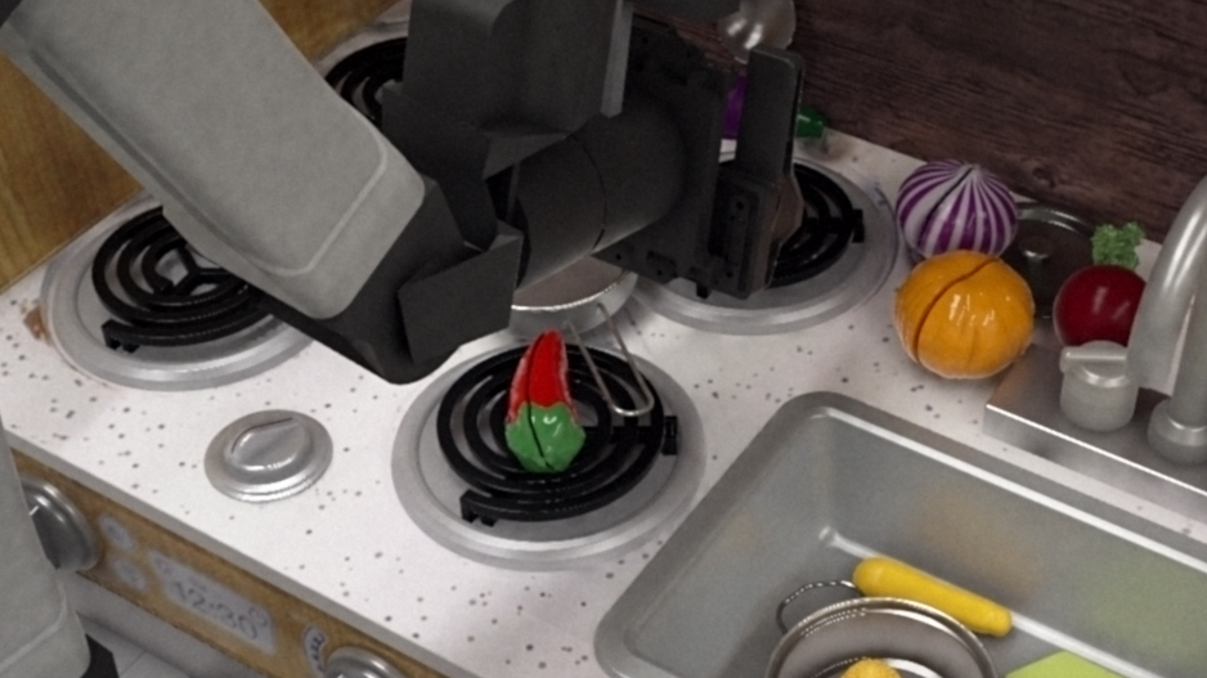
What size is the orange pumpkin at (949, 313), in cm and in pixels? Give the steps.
True size ≈ 6.3 cm
Opposite edges: (893, 313), (1033, 313)
Apparent size = 1033 − 893 = 140 px
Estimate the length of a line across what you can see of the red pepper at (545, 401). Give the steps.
True size ≈ 2.7 cm
Opposite edges: (508, 411), (571, 396)
Apparent size = √((571 − 508)² + (411 − 396)²) = 65 px
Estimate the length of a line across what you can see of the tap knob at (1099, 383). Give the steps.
True size ≈ 3.9 cm
Opposite edges: (1099, 340), (1099, 430)
Apparent size = 430 − 340 = 90 px
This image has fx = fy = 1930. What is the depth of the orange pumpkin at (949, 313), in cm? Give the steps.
Distance = focal length × true size / apparent size = 1930 × 6.3 / 140 = 86.8 cm
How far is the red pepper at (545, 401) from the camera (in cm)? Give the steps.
Distance = focal length × true size / apparent size = 1930 × 2.7 / 65 = 80.2 cm
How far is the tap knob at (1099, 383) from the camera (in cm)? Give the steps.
Distance = focal length × true size / apparent size = 1930 × 3.9 / 90 = 83.6 cm
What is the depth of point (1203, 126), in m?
0.91
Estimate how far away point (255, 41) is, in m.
0.52
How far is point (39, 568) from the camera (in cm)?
53.7
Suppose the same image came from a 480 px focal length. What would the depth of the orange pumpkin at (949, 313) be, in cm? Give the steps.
Distance = focal length × true size / apparent size = 480 × 6.3 / 140 = 21.6 cm
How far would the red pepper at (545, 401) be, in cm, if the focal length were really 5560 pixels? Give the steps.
Distance = focal length × true size / apparent size = 5560 × 2.7 / 65 = 231.0 cm
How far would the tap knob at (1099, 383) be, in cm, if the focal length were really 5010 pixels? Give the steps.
Distance = focal length × true size / apparent size = 5010 × 3.9 / 90 = 217.1 cm
